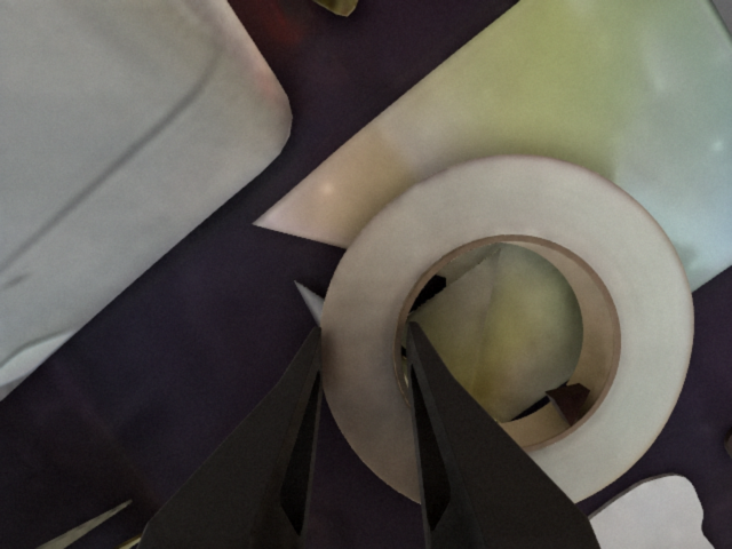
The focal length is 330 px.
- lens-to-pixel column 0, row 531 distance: 177 mm
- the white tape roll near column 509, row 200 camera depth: 119 mm
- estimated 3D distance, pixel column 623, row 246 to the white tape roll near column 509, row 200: 46 mm
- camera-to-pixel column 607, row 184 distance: 119 mm
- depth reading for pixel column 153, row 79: 65 mm
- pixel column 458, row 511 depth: 67 mm
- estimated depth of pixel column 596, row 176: 119 mm
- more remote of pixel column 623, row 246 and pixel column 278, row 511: pixel column 623, row 246
